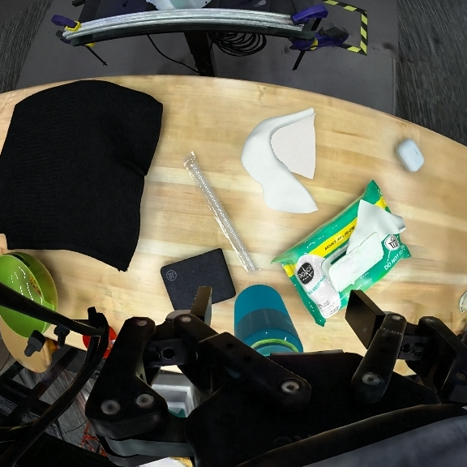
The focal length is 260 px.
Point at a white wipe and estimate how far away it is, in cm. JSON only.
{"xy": [280, 156], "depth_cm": 43.8}
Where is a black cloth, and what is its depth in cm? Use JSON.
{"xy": [96, 192], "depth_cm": 40.0}
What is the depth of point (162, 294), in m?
0.472
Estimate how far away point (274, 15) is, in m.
0.411
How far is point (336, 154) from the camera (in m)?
0.442
